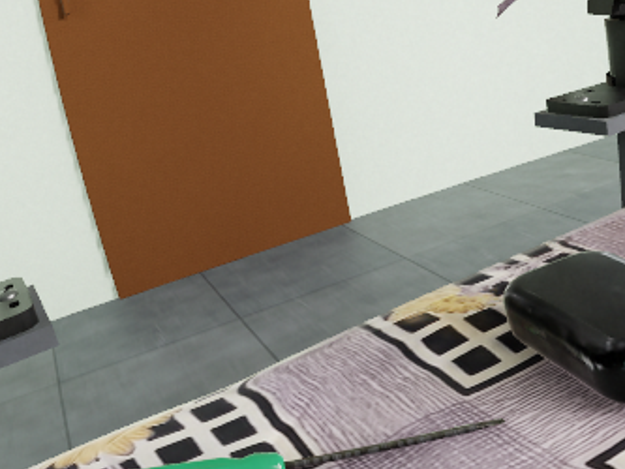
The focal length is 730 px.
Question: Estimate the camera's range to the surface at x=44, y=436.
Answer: 168.2 centimetres

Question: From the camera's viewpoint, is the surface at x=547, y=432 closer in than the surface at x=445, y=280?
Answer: Yes

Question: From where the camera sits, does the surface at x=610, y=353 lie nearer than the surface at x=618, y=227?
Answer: Yes

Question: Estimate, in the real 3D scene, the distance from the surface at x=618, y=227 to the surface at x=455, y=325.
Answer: 13.0 centimetres

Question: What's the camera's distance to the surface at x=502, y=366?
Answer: 27.1 centimetres

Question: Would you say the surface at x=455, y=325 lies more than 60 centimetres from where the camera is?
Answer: No

